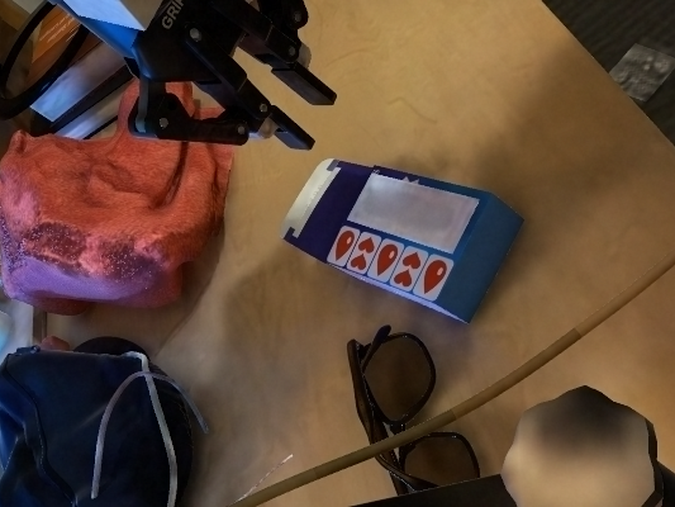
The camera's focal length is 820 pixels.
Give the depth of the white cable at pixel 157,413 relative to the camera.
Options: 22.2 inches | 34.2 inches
22.2 inches
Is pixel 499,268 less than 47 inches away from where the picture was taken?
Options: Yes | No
Yes
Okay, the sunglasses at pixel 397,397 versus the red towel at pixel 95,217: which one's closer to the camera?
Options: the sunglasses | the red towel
the sunglasses
